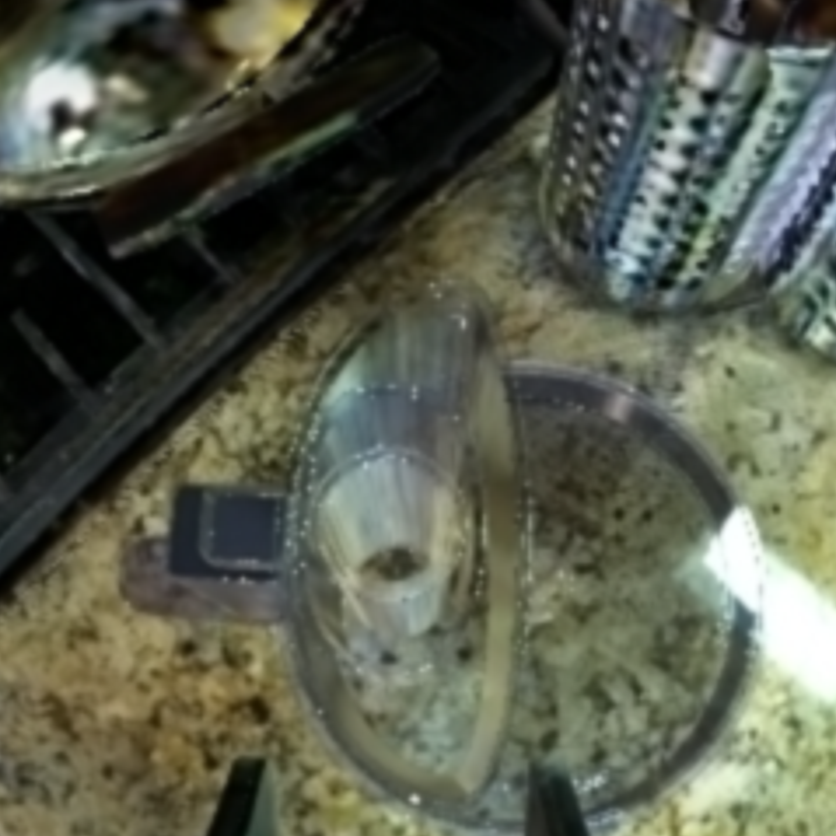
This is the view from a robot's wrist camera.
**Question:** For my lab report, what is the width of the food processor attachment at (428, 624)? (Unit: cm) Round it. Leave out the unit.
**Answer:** 9

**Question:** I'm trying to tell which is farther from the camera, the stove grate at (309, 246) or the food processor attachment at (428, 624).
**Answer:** stove grate

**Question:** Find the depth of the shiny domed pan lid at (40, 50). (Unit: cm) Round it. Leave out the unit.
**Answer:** 31

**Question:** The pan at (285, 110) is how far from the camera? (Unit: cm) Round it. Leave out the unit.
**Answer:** 28

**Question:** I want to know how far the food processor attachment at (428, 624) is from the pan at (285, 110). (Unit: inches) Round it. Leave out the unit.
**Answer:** 7

